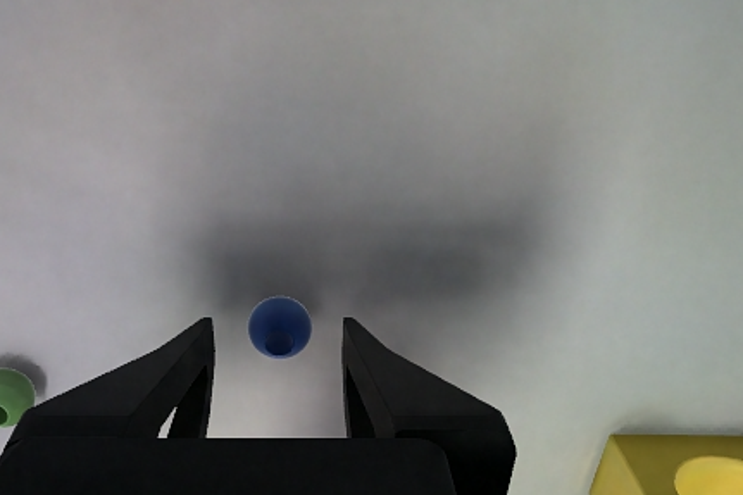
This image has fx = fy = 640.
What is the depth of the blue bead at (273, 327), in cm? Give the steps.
Physical span ≈ 1.8 cm
Edges: (248, 327), (311, 327)
Apparent span = 311 - 248 = 63 px
Depth = focal length * physical span / apparent span = 640 * 1.8 / 63 = 18.3 cm
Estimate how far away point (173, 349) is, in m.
0.144
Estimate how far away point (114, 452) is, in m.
0.099
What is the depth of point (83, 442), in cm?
10.0
